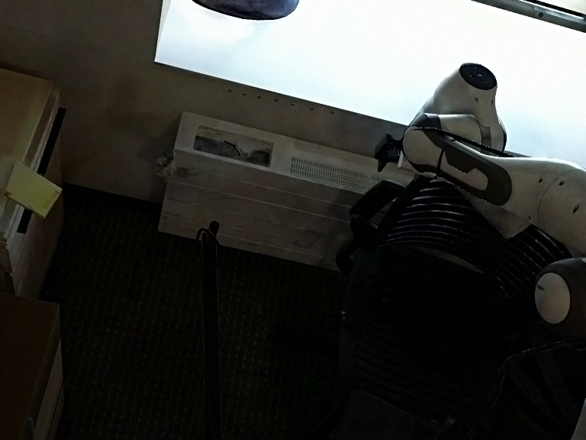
**Does the camera see the spot at pixel (297, 257) from a shorter distance than the black chair at (391, 349)? Return a boolean.**
False

**Does the camera see the spot at pixel (301, 319) from a shorter distance than the spot at pixel (383, 353)? Return a boolean.**
False

**Does the camera see the spot at pixel (20, 156) from a shorter distance than the spot at pixel (328, 170)? Return a boolean.**
True

**Does the camera see the spot at pixel (62, 10) from a shorter distance than the spot at pixel (130, 370)? Return a boolean.**
True

